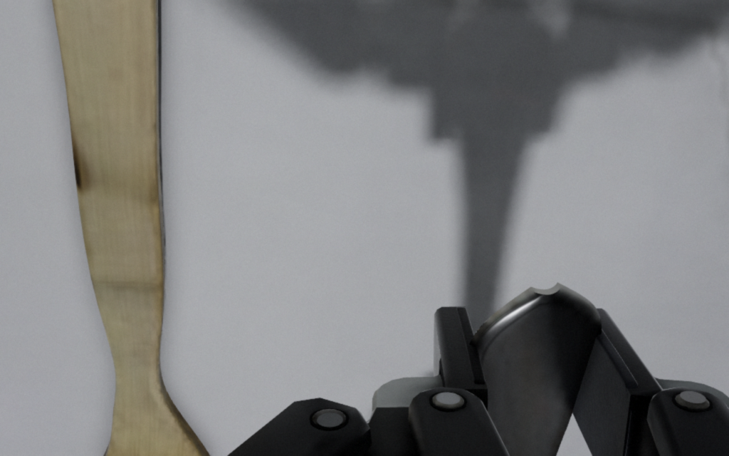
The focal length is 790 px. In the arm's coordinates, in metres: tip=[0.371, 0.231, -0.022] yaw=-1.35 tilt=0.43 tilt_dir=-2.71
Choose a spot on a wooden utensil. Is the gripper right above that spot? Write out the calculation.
Wooden utensil: at (119, 232)
Going straight down, the gripper lands at: (457, 139)
Gap right in the picture ≈ -0.097 m
Gap up in the picture ≈ -0.022 m
Picture right, in the arm's axes = (cos(yaw), sin(yaw)) = (cos(-1.35), sin(-1.35)) = (0.219, -0.976)
Picture up, in the arm's axes = (-sin(yaw), cos(yaw)) = (0.976, 0.219)
Move = gap right × picture right + gap up × picture up = -0.097 × (0.219, -0.976) + (-0.022) × (0.976, 0.219) = (-0.043, 0.090) m
Target = tip + move = (0.371, 0.231) + (-0.043, 0.090) = (0.328, 0.321) m
Distance to move = √((-0.043)² + 0.090²) = 0.100 m
Lined up (within 0.02 m)? 0.100 ≥ 0.02, so no
